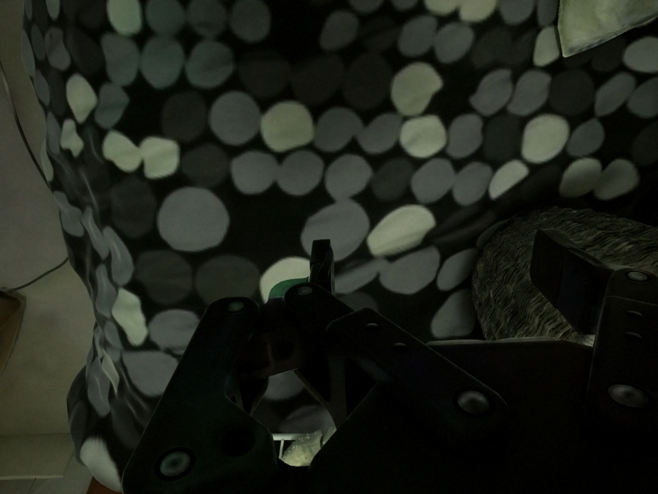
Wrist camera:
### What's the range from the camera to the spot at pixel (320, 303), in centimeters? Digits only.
11.1

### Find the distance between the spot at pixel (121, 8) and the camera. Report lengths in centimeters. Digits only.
40.7

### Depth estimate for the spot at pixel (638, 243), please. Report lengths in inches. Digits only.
14.4

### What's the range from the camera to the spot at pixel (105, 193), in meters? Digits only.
0.523

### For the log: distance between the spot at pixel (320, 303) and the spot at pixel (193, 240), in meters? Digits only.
0.424

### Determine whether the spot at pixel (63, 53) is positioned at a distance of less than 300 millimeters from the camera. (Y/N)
N

